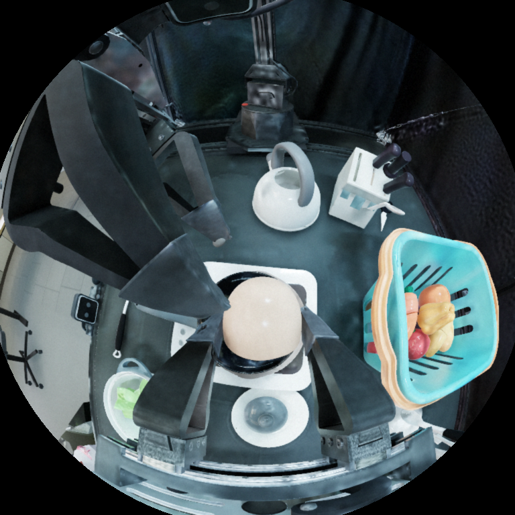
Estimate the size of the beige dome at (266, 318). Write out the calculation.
True span ~ 4.1 cm
Edge pixels: (223, 318), (301, 318)
Span in the image = 301 - 223 = 78 px
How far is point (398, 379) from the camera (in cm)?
10.1
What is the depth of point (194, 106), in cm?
43.6
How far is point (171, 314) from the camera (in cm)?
18.0
